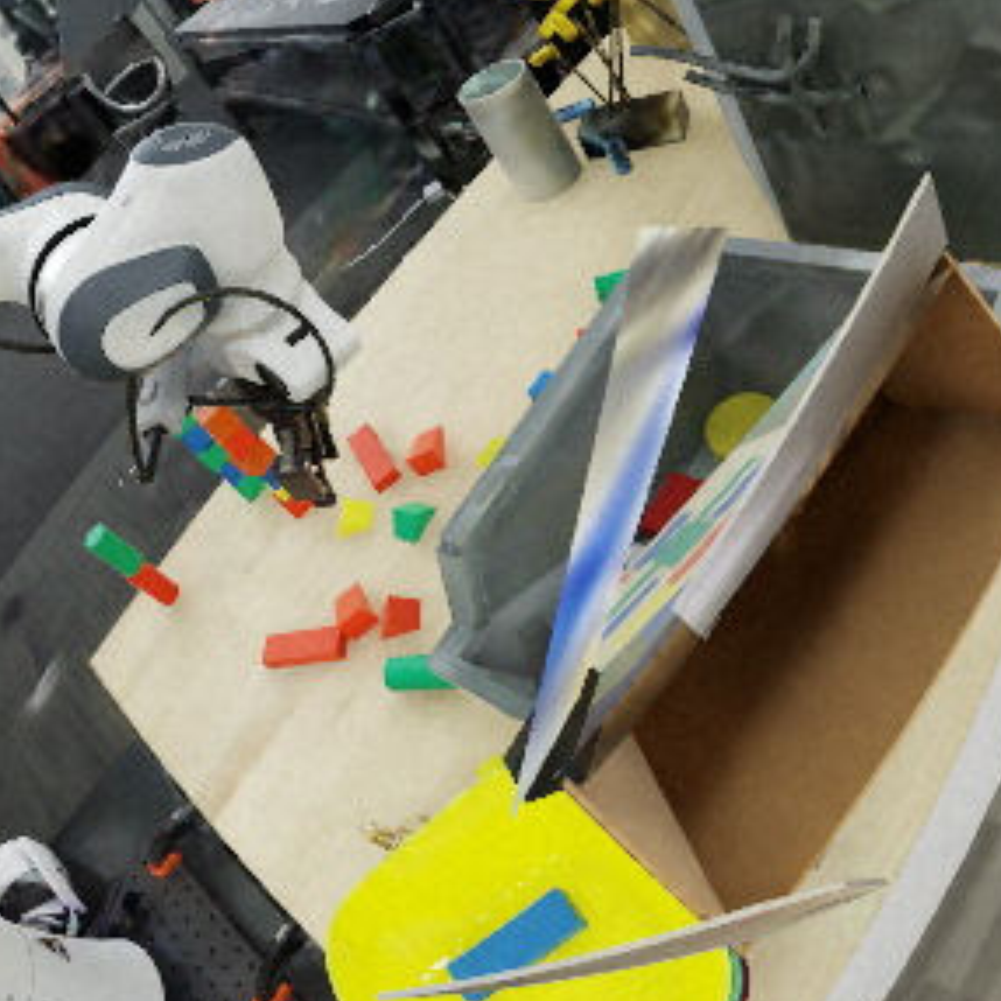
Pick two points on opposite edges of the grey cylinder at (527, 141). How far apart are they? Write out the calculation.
Real span ≈ 17.8 cm
Opposite edges: (485, 70), (559, 193)
Span in pixels = √((559 - 485)² + (193 - 70)²) = 144 px
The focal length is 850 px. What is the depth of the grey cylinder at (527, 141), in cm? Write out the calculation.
Depth = focal length × real span / span in pixels = 850 × 17.8 / 144 = 105.1 cm
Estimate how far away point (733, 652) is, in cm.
42.6
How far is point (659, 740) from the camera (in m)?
0.414
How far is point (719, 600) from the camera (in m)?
0.241
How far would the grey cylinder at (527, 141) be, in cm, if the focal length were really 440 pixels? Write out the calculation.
Depth = focal length × real span / span in pixels = 440 × 17.8 / 144 = 54.4 cm
